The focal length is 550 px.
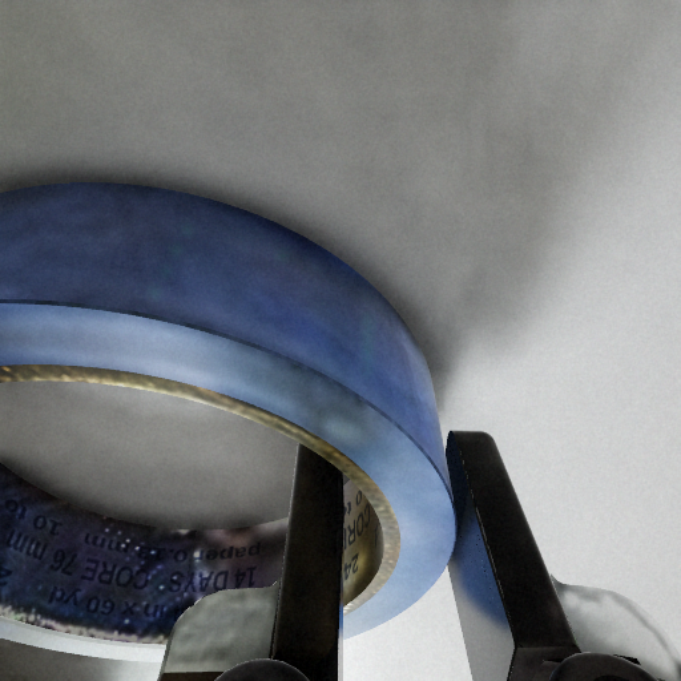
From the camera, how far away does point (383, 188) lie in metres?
0.069

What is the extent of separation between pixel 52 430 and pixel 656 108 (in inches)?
4.21

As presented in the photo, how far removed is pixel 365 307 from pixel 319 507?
0.027 m

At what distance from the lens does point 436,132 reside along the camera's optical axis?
65 millimetres

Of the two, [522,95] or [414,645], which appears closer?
[522,95]

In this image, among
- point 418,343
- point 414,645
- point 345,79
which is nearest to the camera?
point 345,79

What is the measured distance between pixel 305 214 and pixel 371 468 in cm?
3.4

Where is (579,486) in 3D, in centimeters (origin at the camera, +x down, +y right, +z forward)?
(3.1, 5.0, 11.5)

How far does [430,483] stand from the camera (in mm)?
70

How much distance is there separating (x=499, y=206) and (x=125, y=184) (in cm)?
4.7

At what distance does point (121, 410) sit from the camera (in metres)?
0.098

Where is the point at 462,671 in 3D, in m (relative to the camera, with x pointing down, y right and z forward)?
(0.116, 0.043, 0.192)

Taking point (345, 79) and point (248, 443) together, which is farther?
point (248, 443)

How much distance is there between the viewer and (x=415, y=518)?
0.075 m

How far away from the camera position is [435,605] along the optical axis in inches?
6.09

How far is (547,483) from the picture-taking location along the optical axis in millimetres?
114

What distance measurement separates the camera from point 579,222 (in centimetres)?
7.3
